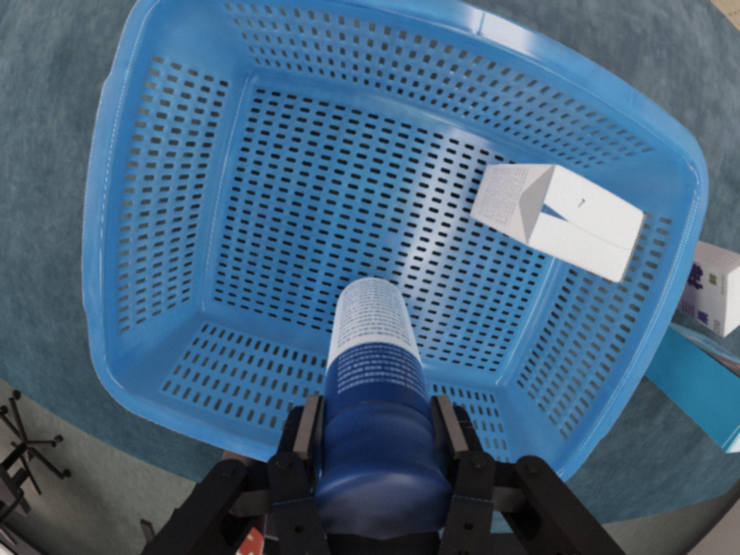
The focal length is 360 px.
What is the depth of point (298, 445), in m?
0.114
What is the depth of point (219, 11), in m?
0.139
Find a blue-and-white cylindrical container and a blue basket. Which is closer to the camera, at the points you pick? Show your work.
Blue-and-white cylindrical container: pixel (362, 340), depth ≈ 16.3 cm
Blue basket: pixel (164, 346), depth ≈ 22.7 cm
Depths: 16.3 < 22.7
Answer: blue-and-white cylindrical container
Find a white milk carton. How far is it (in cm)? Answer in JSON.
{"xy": [595, 231], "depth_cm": 14.7}
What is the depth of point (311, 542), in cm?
7.1
